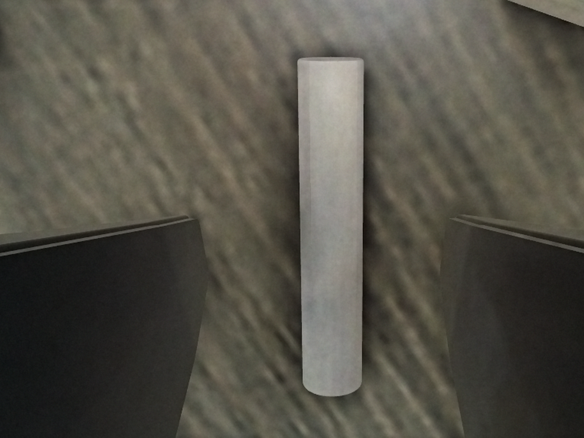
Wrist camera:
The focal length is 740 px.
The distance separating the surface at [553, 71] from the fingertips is 4.0 centimeters.
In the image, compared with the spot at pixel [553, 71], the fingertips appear lower.
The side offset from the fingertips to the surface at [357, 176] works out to 0.5 centimeters to the right.
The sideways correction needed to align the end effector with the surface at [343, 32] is 0.3 centimeters to the right.
